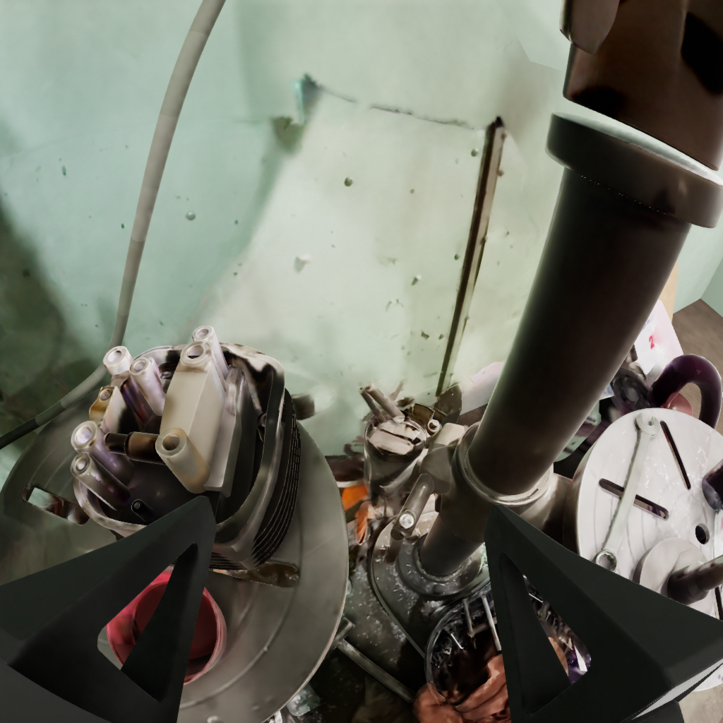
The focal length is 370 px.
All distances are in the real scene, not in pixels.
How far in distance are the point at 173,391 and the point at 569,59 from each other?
0.242 m

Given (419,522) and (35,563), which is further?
(419,522)

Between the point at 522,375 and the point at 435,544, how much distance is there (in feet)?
1.183

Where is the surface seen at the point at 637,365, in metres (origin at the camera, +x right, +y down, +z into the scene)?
(0.716, 0.010, 0.788)

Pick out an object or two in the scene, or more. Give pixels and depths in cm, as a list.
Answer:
- cord (157,166): 13.2 cm
- grey metal wrench (627,502): 27.1 cm
- dark drill press column (651,186): 10.7 cm

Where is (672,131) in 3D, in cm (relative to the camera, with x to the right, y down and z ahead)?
(11.9, -8.8, 8.8)

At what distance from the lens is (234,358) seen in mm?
209

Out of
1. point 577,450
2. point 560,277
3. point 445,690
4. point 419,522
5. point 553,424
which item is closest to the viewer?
point 560,277

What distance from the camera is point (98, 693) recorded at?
3.7cm

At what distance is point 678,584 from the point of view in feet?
0.619

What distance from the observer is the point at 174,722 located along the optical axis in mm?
57

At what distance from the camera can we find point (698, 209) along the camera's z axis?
0.103m

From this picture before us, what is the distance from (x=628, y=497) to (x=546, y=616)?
37.8 cm

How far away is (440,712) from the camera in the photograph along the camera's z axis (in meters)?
0.351

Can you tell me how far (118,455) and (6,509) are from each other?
6.62 inches

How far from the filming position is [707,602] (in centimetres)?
17.9

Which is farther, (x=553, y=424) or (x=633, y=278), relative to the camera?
(x=553, y=424)

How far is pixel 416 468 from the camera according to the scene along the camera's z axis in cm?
70.3
